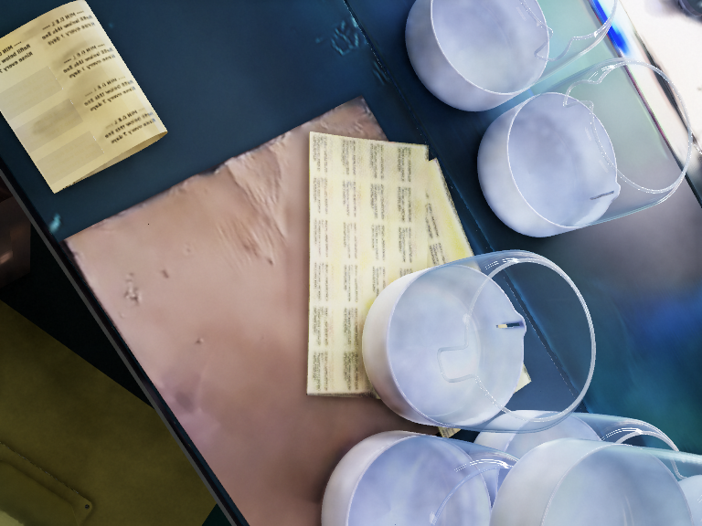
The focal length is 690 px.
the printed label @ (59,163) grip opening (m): 0.026
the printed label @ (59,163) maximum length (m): 0.060
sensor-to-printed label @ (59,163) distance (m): 0.671
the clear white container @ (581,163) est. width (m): 0.166
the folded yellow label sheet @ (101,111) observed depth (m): 0.675
